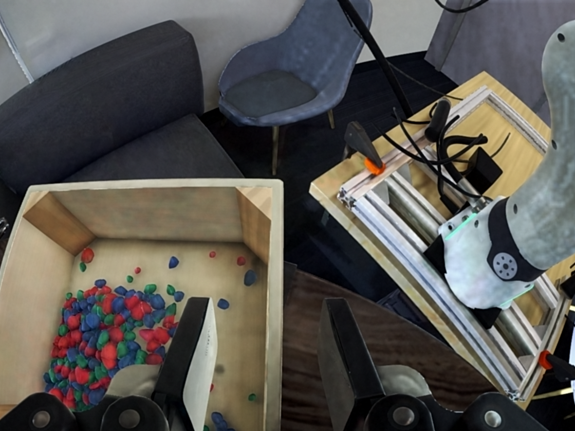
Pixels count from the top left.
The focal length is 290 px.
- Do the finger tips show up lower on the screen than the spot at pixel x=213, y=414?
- No
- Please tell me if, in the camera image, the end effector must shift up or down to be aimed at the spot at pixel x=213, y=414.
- Down
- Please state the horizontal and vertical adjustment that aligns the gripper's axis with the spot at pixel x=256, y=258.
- Left: 0.5 cm, then down: 1.5 cm
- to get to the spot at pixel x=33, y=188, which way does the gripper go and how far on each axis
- Left: 12.0 cm, then up: 3.6 cm, then forward: 4.5 cm
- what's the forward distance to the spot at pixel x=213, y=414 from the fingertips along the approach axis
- 0.7 cm
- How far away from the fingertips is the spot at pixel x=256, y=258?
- 7.4 cm
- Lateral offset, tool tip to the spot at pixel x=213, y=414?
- Left: 2.5 cm
